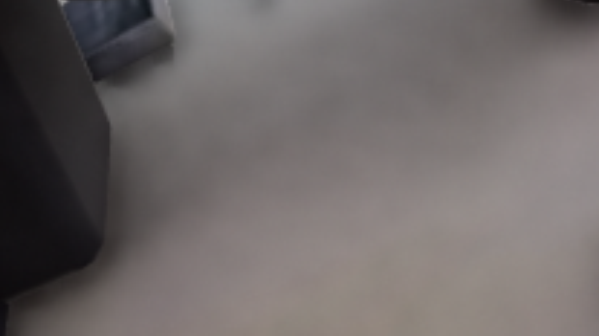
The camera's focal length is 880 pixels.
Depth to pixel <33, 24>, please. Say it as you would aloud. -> Two hundred sixty-seven millimetres.
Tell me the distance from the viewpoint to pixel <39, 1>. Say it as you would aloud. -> Two hundred seventy-five millimetres.
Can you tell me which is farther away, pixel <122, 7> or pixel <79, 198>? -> Pixel <122, 7>.
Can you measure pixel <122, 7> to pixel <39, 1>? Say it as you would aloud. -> Eighty-seven millimetres.
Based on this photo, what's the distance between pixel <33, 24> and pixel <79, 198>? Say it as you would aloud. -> Fifty-seven millimetres.
